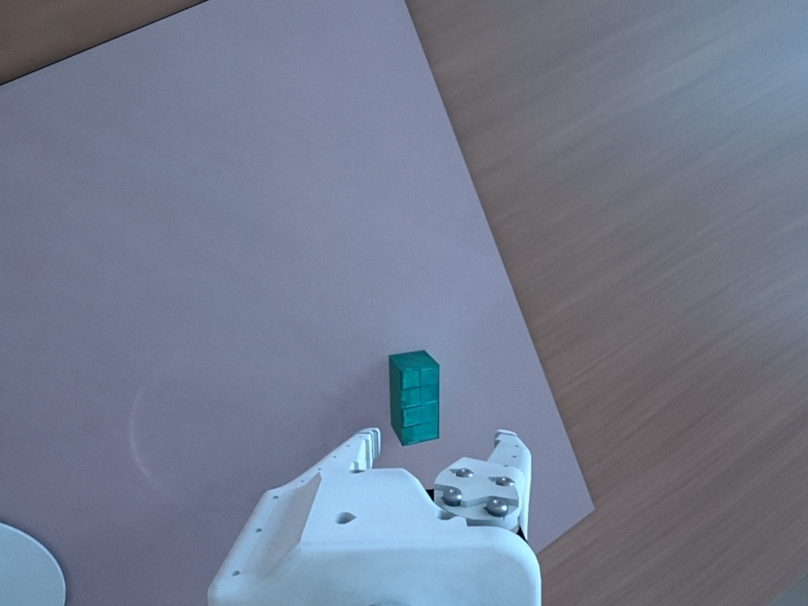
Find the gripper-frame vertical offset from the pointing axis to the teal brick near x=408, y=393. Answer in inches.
You'd move 0.5 inches up.

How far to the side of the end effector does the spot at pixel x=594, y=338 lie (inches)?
4.5 inches to the right, approximately.

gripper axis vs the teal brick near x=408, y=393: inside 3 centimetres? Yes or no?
yes

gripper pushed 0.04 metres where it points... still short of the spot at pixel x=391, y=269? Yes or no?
no

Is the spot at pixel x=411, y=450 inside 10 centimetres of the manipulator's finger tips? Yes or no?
yes

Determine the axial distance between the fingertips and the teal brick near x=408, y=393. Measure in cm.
Approx. 1.6 centimetres.

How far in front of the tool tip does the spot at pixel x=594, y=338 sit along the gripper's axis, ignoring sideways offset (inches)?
Roughly 3.0 inches.

